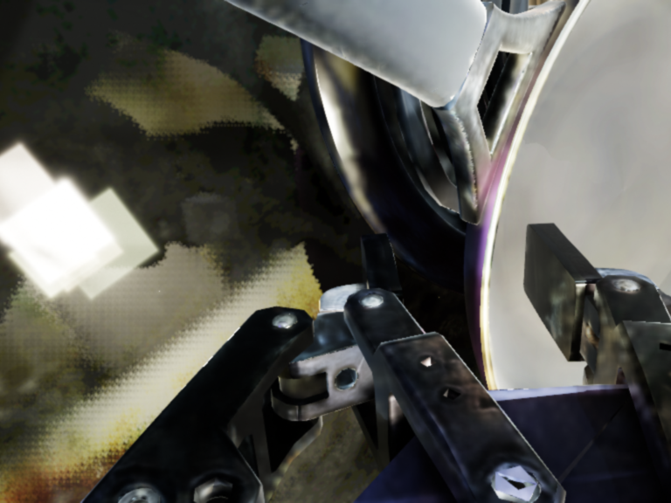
lens-to-point at (33, 266) distance = 14.5cm
the point at (615, 81) distance from viewpoint = 20.8cm
camera range to the stove burner coil seen at (424, 160) = 18.1cm
depth reading for the point at (619, 71) = 20.7cm
the point at (612, 485) camera range = 7.8cm
